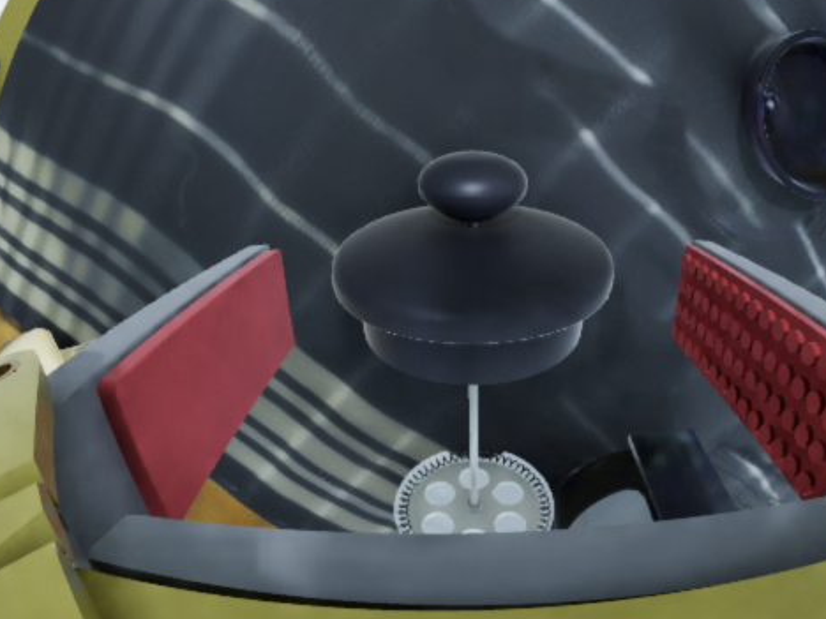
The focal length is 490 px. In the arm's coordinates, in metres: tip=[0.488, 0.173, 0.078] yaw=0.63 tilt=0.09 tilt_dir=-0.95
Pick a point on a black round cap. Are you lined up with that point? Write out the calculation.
Black round cap: pixel (819, 154)
Going straight down, the gripper lands at: (476, 213)
Gap right in the picture ≈ 0.126 m
Gap up in the picture ≈ 0.032 m
Picture right, in the arm's axes = (cos(yaw), sin(yaw)) = (cos(0.63), sin(0.63)) = (0.808, 0.589)
Picture up, in the arm's axes = (-sin(yaw), cos(yaw)) = (-0.589, 0.808)
Move = gap right × picture right + gap up × picture up = 0.126 × (0.808, 0.589) + 0.032 × (-0.589, 0.808) = (0.083, 0.100) m
New position = tip + move = (0.488, 0.173) + (0.083, 0.100) = (0.571, 0.273) m
Length of the move = √(0.083² + 0.100²) = 0.130 m
Lined up (within 0.02 m)? 0.130 ≥ 0.02, so no
